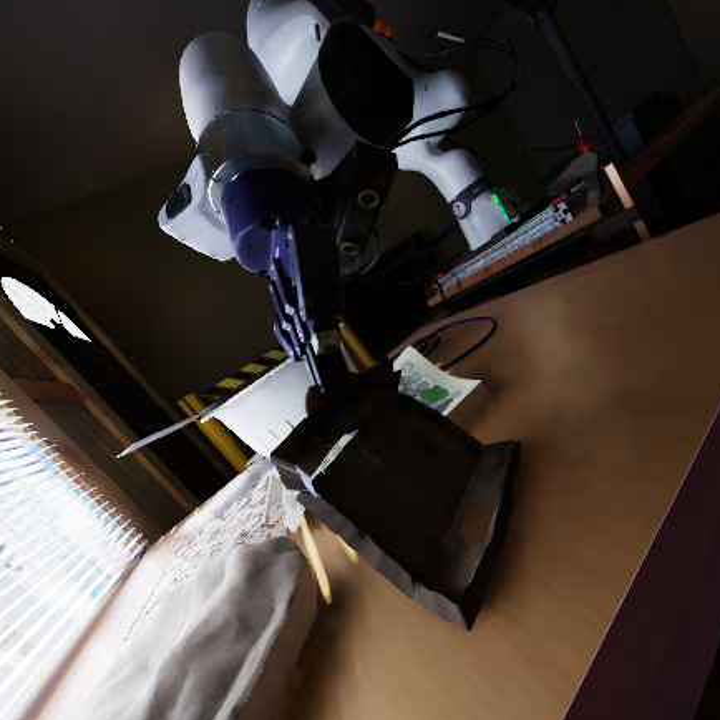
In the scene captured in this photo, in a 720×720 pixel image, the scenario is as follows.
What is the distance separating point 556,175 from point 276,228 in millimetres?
1326

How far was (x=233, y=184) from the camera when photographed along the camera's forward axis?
26.3 cm

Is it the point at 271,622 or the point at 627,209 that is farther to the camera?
the point at 627,209

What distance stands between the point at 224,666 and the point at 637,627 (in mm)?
208

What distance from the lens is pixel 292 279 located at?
0.24m

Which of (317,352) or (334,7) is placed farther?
(334,7)

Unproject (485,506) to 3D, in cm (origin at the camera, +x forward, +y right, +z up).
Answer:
(21.3, 8.7, -9.6)

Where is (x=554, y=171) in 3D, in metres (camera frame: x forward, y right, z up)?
(1.126, 0.744, 0.716)

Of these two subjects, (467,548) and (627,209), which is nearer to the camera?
(467,548)

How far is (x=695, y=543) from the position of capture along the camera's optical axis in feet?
0.44

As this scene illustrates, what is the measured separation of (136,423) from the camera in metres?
1.67

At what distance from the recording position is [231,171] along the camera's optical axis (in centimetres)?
27.0

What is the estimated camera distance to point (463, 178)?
0.79 metres

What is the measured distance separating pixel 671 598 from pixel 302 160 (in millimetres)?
359

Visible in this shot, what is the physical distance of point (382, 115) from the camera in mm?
303

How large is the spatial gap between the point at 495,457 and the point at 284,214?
0.765 ft

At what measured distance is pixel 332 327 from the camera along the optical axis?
233 mm

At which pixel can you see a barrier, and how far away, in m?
[211, 397], 1.312 m
